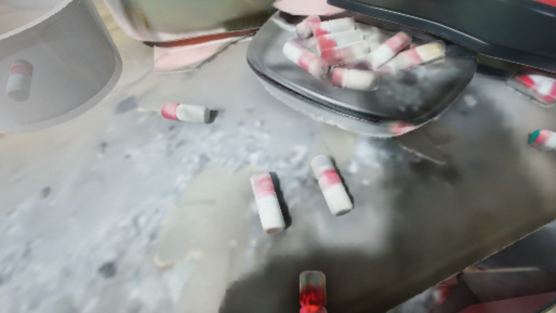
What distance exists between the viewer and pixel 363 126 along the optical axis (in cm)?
11.2

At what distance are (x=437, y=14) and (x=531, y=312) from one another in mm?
426

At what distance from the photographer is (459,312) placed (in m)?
0.522

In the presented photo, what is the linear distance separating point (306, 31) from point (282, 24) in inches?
1.20

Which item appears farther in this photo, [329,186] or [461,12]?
[461,12]

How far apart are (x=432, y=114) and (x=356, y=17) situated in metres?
0.085

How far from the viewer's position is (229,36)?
0.574ft

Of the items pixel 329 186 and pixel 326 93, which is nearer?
pixel 329 186

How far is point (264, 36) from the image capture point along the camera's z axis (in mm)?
153

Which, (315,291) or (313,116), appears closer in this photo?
(315,291)

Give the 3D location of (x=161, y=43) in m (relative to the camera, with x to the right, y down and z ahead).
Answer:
(-0.075, -0.073, 0.173)

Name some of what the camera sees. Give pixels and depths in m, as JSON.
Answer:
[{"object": "pink offcut", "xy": [301, 1], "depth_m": 0.156}, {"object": "red white cylinder", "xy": [388, 53], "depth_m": 0.125}]

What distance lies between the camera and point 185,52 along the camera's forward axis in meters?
0.166

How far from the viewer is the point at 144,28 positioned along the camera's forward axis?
0.505 feet

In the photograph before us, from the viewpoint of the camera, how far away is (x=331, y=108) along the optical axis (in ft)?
0.371

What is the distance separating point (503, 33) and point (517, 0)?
1.58 inches

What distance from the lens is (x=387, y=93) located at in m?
0.121

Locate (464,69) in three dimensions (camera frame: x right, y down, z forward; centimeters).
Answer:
(9.2, -4.2, 12.8)
